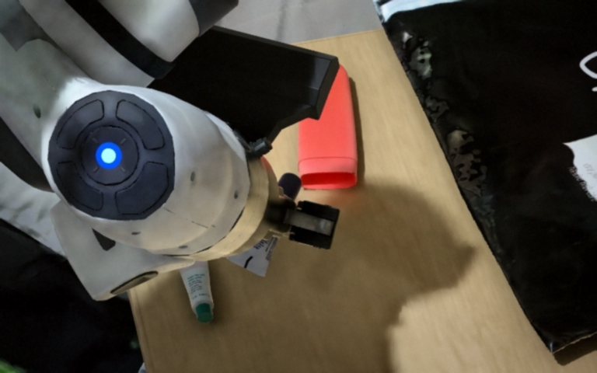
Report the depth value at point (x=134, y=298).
1.59 metres
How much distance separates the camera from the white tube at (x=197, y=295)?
1.58 metres
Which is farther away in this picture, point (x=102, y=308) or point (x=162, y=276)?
point (x=102, y=308)
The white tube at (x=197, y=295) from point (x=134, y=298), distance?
0.05 metres
